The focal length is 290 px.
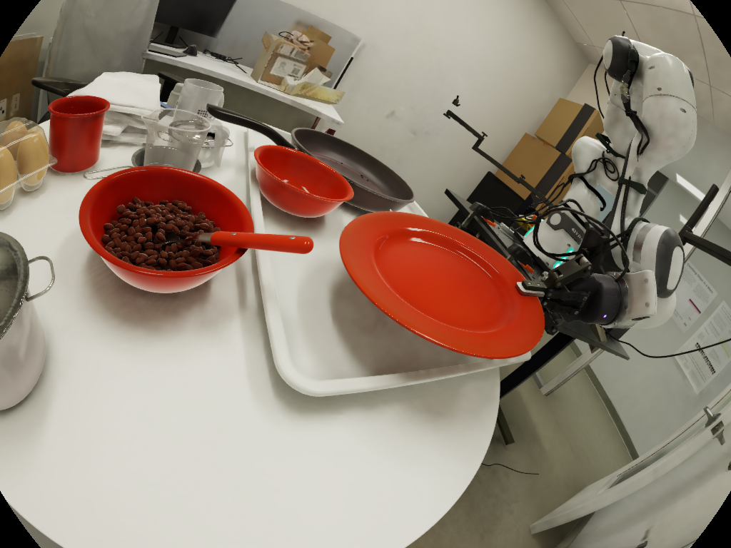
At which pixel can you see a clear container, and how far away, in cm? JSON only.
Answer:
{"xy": [174, 148], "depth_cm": 26.3}

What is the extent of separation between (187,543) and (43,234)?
28.8 centimetres

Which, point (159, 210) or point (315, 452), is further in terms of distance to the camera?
point (159, 210)

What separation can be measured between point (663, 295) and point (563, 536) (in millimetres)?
1678

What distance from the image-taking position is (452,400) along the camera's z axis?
0.305m

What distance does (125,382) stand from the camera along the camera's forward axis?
0.143 meters

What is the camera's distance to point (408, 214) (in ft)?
1.364

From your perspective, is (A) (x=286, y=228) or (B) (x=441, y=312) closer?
(B) (x=441, y=312)

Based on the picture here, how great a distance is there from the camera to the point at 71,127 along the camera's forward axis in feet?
0.596

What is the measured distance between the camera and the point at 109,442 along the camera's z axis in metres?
0.109

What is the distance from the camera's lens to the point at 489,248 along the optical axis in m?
0.407

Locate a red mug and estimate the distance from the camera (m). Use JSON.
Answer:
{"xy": [70, 142], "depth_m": 0.191}

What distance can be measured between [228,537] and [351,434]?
129 millimetres

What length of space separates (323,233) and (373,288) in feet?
0.620

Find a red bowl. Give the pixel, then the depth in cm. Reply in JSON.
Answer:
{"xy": [298, 183], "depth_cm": 47.6}

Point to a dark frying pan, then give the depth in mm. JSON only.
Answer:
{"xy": [373, 181], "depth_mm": 736}

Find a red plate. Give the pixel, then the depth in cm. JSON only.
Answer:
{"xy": [464, 307], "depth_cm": 30.0}

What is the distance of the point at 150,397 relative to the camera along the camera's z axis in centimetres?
14.8

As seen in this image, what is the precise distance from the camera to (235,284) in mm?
268

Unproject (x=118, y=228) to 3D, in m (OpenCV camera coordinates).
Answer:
(-0.216, -0.040, 0.190)

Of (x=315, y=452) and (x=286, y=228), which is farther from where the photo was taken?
(x=286, y=228)

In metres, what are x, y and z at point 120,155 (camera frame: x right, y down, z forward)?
(-0.356, -0.173, 0.295)
